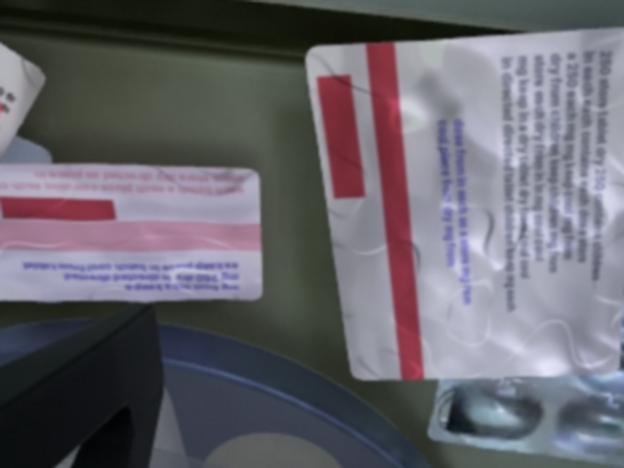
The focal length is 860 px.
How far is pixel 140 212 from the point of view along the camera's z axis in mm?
212

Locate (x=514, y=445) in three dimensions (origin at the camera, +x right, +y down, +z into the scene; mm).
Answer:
(59, 61, 250)

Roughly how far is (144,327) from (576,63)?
10.4 centimetres

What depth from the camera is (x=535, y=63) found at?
0.171 meters

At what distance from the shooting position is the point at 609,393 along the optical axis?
0.235m

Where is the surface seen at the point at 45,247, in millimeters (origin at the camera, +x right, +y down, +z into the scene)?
(-64, 3, 217)

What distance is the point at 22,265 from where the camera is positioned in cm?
22.2

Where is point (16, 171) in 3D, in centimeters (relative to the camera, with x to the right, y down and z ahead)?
(-6.7, -1.4, 20.4)

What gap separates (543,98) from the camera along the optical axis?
0.175 m

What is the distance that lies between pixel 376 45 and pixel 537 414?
0.408 feet

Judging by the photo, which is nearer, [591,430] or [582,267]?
[582,267]

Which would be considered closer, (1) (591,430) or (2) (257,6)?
(2) (257,6)

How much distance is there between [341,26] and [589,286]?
0.085 meters

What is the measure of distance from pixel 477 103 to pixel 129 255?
95 millimetres

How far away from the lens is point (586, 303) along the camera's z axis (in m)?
0.204

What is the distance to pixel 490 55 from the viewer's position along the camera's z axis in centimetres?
17.1

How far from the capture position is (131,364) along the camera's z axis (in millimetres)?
110

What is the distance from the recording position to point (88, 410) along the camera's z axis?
3.80 inches

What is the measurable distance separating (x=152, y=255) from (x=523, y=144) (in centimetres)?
9.5

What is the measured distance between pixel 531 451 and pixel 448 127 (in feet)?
0.381
